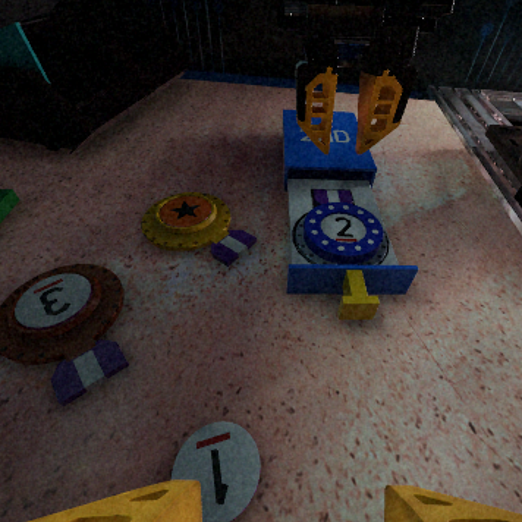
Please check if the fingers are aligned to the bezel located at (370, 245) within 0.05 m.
no
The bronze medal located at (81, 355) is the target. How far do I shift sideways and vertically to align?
left 0.118 m; up 0.004 m
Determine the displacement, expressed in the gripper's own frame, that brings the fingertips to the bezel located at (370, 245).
right 0.056 m; up 0.066 m; forward 0.151 m
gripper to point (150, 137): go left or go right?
left
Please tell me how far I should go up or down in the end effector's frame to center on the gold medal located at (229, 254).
up 0.060 m
